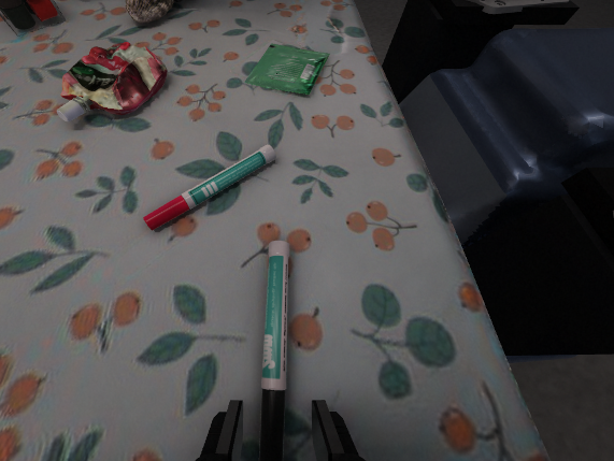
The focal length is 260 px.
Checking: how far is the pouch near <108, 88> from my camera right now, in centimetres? The depth is 24.6 cm.
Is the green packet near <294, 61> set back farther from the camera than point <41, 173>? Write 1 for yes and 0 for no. 1
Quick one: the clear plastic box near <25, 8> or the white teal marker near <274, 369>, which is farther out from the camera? The clear plastic box lies farther out.
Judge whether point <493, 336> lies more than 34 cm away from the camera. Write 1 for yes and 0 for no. 0
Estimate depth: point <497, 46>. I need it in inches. I'd estimate 15.9 in.
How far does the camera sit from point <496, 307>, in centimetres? Roughly 38.6 cm.
